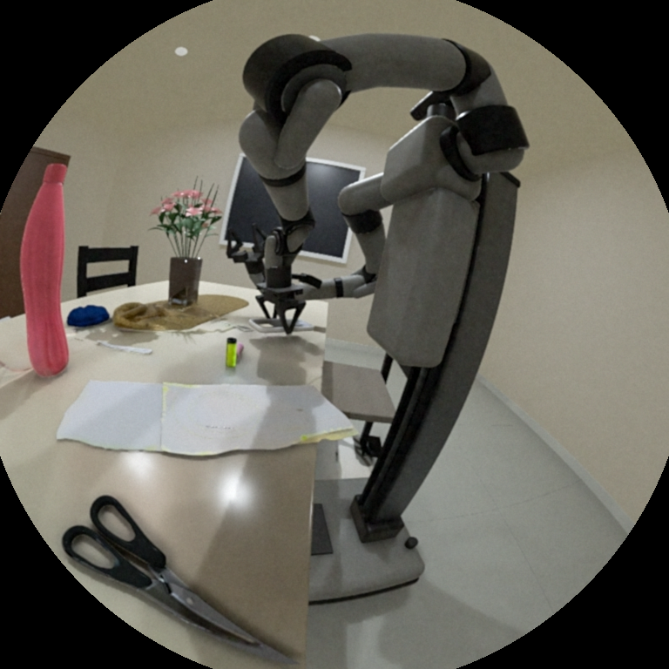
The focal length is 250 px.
Query: Depth reading at the dark brown vase at (x=179, y=272)?
Result: about 62.4 centimeters
Query: Depth reading at the golden brown cloth at (x=136, y=313)?
Result: about 46.3 centimeters
Query: Depth reading at the black handled scissors at (x=115, y=502)?
Result: about 10.0 centimeters
Query: Depth reading at the blue cloth at (x=92, y=318)?
Result: about 36.2 centimeters
Query: Depth reading at the pink bottle at (x=60, y=362)?
Result: about 19.3 centimeters
